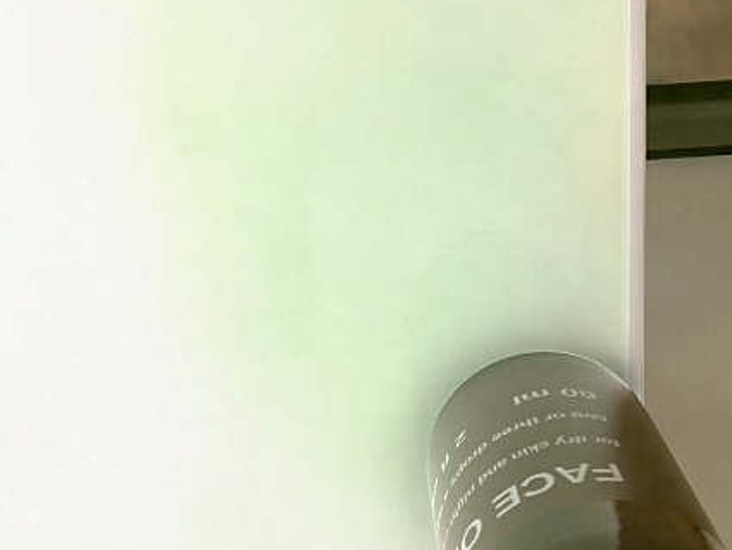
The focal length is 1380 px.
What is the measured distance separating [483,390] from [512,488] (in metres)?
0.04

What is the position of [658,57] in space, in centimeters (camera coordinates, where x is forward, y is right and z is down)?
(109.2, 23.0, -17.1)

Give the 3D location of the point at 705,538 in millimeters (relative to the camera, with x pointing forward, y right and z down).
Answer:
(168, 41, 32)

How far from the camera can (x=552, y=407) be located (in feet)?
0.65

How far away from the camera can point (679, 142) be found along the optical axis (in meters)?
0.96

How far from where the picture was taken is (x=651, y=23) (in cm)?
108.4

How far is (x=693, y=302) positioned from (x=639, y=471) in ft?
1.59

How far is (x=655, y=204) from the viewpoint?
0.83 meters

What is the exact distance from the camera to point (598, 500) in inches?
6.69

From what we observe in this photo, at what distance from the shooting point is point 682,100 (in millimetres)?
1086

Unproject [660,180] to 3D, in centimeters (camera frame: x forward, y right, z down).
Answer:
(88.7, 18.8, -6.1)

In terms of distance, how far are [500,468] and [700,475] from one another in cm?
30.7

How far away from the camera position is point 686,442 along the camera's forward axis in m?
0.50

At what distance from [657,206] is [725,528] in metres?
0.41

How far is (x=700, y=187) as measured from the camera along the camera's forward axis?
863 mm

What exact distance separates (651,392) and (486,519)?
38.3 centimetres

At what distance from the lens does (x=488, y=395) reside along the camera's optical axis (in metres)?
0.21
